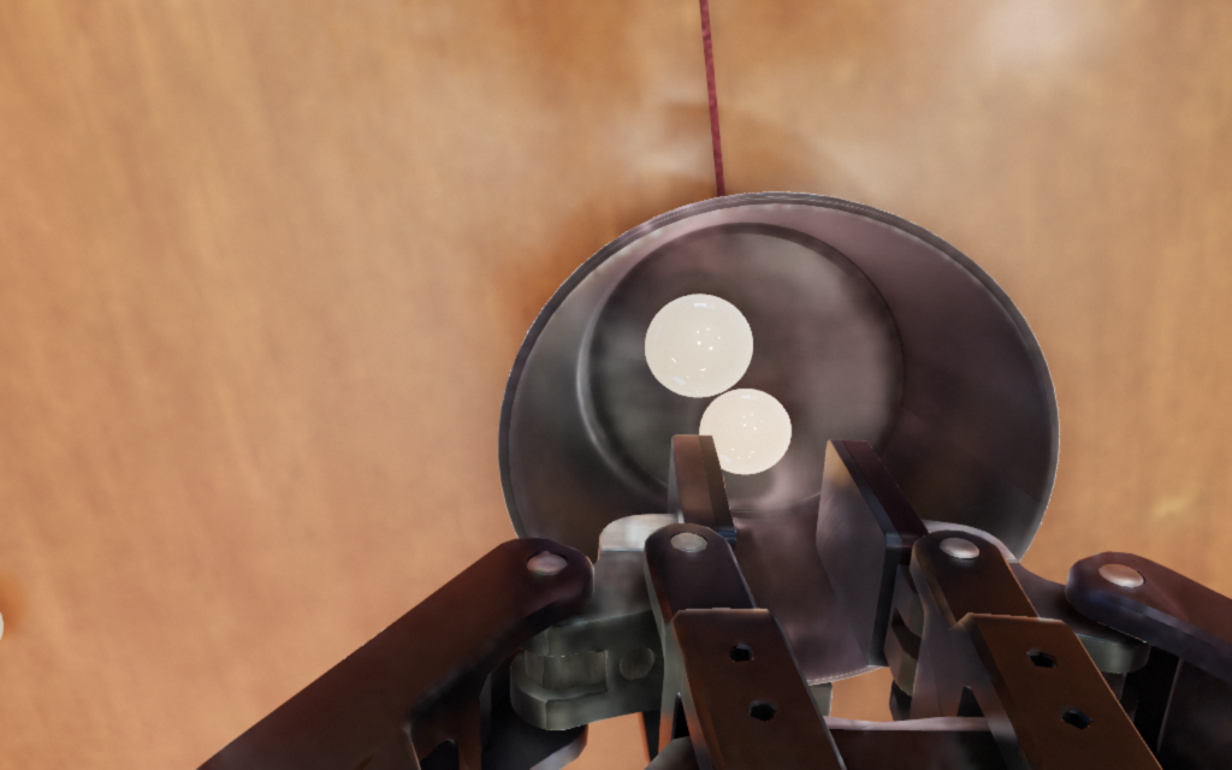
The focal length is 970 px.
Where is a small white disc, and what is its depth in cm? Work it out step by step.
Location: (751, 418)
Edges: (723, 393), (771, 465)
Size in the image = √((771 − 723)² + (465 − 393)²) = 87 px
Real size ≈ 1.7 cm
Depth = focal length × real size / size in the image = 970 × 1.7 / 87 = 19.0 cm
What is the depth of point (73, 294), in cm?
18.7
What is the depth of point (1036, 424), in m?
0.158
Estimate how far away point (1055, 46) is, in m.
0.174
